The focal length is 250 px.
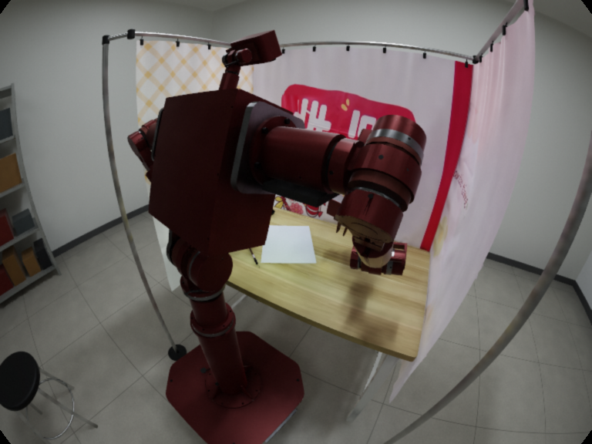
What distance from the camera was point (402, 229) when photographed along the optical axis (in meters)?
1.05

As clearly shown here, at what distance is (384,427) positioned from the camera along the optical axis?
2.928ft

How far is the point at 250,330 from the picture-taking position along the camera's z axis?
57.72 inches

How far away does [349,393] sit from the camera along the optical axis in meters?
1.09

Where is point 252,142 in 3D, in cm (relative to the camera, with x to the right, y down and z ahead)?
(-6.9, -12.6, 37.5)

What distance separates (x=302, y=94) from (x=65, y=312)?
2.27m

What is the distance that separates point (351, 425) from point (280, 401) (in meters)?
0.43

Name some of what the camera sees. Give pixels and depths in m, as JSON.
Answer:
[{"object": "booth curtain", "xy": [477, 211], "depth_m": 0.469}]

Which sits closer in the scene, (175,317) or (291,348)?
(291,348)

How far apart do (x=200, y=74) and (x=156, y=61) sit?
216 millimetres

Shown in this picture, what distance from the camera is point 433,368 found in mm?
1177

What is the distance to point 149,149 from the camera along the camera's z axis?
2.388 ft

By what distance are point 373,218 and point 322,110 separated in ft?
2.86

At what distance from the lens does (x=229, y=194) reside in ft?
1.41

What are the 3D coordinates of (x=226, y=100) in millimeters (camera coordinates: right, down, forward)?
(-119, -207, 379)

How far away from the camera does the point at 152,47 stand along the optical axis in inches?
24.31

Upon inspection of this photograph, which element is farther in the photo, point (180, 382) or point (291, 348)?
point (291, 348)

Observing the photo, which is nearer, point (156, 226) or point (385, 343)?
point (385, 343)
